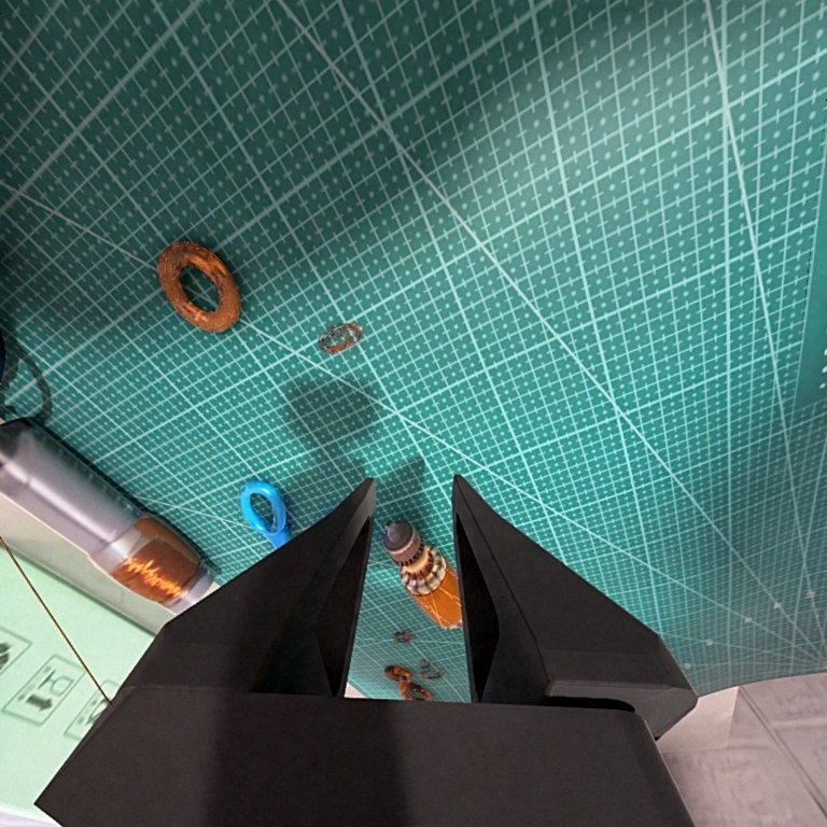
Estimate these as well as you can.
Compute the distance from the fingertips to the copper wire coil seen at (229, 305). about 11.6 cm
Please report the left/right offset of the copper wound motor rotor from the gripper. 1.4 cm to the right
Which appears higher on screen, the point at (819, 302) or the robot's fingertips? the point at (819, 302)
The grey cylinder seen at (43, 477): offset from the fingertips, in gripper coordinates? 20.8 cm to the left, 2.5 cm down, 2.9 cm forward
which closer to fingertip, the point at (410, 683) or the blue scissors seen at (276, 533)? the blue scissors seen at (276, 533)
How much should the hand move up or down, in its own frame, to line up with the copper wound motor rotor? 9.1 cm down
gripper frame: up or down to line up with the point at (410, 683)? down
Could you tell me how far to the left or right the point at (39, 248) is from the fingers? 16.5 cm to the left
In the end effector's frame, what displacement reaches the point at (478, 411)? 3.4 cm to the right, 1.0 cm up, 4.9 cm forward
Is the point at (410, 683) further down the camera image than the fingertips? yes
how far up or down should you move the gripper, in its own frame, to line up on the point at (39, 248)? 8.7 cm up
